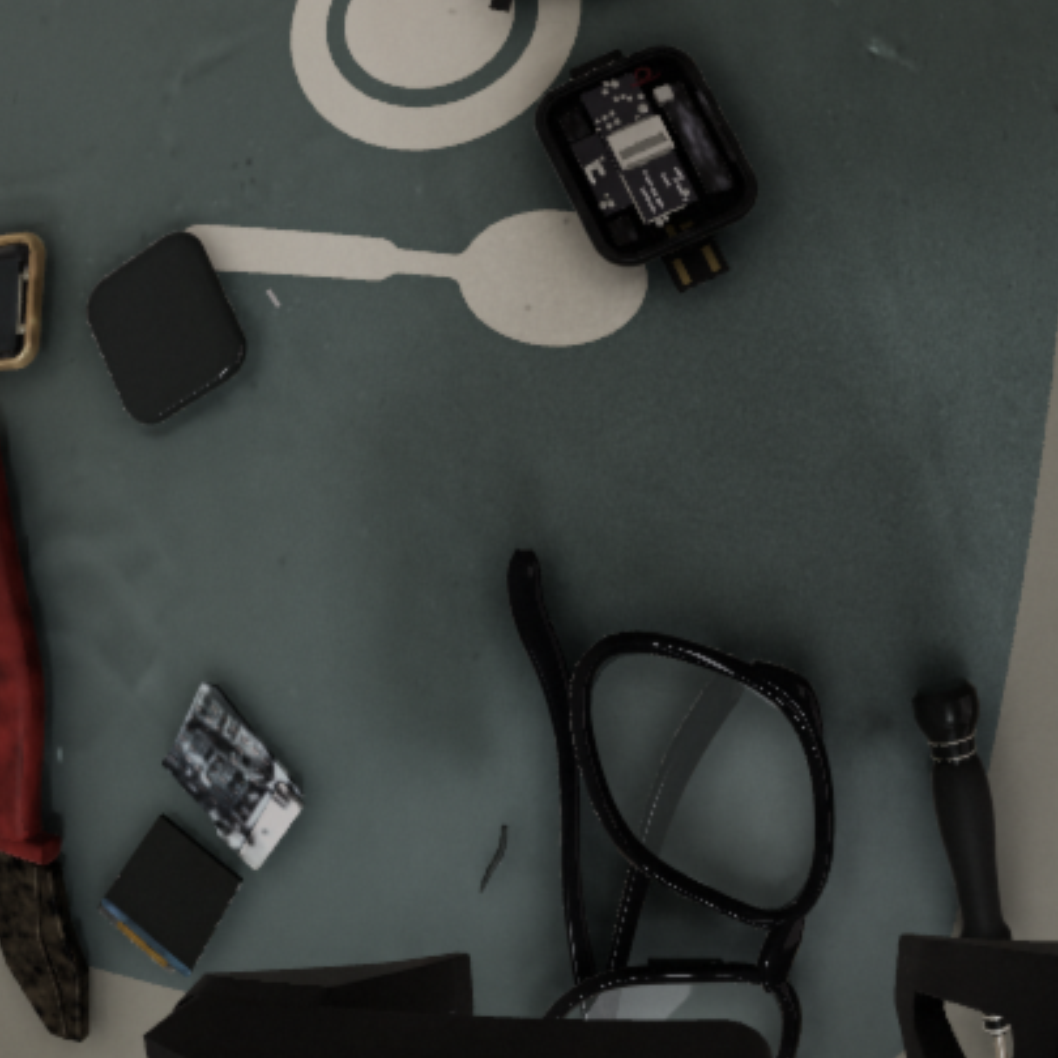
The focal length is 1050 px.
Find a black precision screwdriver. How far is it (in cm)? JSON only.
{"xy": [970, 847], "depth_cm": 23.2}
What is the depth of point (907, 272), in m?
0.230
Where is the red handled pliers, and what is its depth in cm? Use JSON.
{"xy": [9, 824], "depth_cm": 23.2}
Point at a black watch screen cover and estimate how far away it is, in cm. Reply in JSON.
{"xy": [178, 304], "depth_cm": 22.5}
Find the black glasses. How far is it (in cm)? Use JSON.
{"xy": [672, 787], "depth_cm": 23.6}
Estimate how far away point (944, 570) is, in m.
0.239
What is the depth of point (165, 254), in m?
0.223
